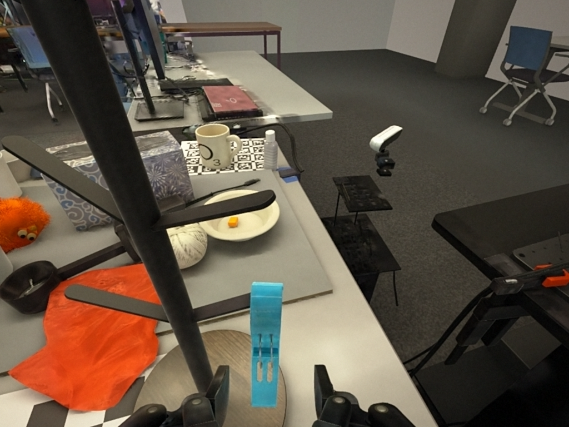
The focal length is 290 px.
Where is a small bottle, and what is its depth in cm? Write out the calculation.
Location: (273, 148)
Opposite edges: (270, 168), (271, 142)
Size in pixels = √((271 − 270)² + (168 − 142)²) = 26 px
Physical size ≈ 7.1 cm
Distance from the camera = focal length × physical size ÷ size in pixels = 290 × 7.1 ÷ 26 = 79.2 cm
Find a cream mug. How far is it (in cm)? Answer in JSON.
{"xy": [208, 147], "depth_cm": 72.5}
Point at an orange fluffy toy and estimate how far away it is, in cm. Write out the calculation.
Location: (16, 218)
Opposite edges: (26, 197), (26, 245)
Size in pixels = 245 − 197 = 48 px
Physical size ≈ 8.8 cm
Distance from the camera = focal length × physical size ÷ size in pixels = 290 × 8.8 ÷ 48 = 53.2 cm
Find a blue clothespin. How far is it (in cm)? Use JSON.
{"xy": [264, 293], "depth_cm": 20.0}
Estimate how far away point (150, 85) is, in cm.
142.5
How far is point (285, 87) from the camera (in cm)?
142.5
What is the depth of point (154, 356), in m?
0.37
